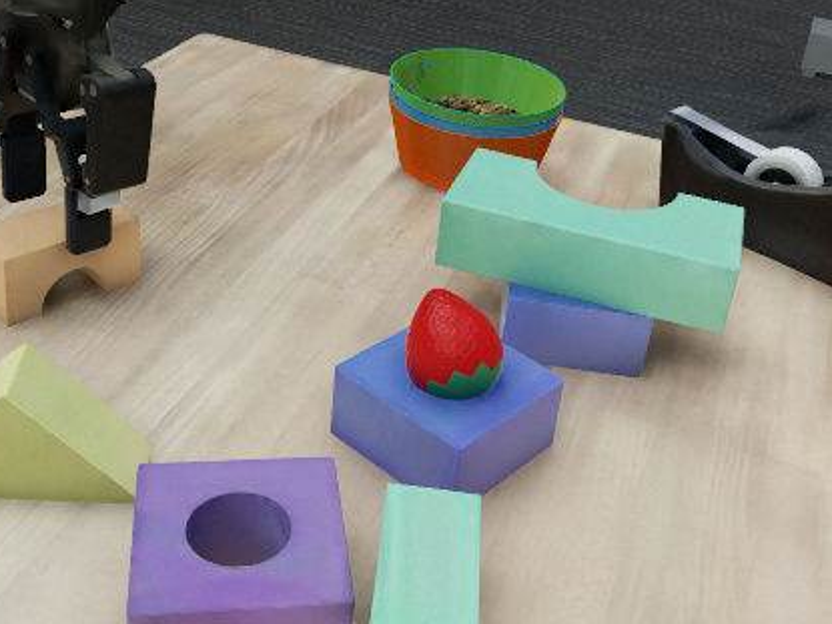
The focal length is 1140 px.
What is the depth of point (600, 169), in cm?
81.7
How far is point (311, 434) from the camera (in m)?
0.522
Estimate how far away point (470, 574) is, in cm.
40.7
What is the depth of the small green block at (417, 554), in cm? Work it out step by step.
Actual span ~ 3.6 cm
Edges: (379, 553), (478, 556)
Span in pixels = sqrt((478 - 379)**2 + (556 - 553)**2) = 99 px
Depth = focal length * actual span / span in pixels = 1140 * 3.6 / 99 = 41.5 cm
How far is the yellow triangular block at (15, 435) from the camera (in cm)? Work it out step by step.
Actual span ~ 6.2 cm
Edges: (12, 499), (20, 345)
Span in pixels = sqrt((20 - 12)**2 + (499 - 345)**2) = 154 px
Depth = focal length * actual span / span in pixels = 1140 * 6.2 / 154 = 45.9 cm
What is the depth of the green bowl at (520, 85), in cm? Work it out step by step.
Actual span ~ 11.9 cm
Edges: (391, 78), (565, 97)
Span in pixels = sqrt((565 - 391)**2 + (97 - 78)**2) = 175 px
Depth = focal length * actual span / span in pixels = 1140 * 11.9 / 175 = 77.5 cm
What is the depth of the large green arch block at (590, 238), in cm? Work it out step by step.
Actual span ~ 15.1 cm
Edges: (441, 204), (739, 272)
Span in pixels = sqrt((739 - 441)**2 + (272 - 204)**2) = 306 px
Depth = focal length * actual span / span in pixels = 1140 * 15.1 / 306 = 56.3 cm
